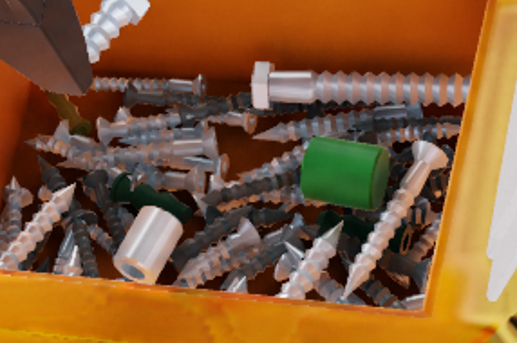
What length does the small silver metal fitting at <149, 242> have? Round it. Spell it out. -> two centimetres
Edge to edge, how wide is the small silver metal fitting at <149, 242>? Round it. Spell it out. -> one centimetre
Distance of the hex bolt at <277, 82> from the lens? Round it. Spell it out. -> fifty-four centimetres
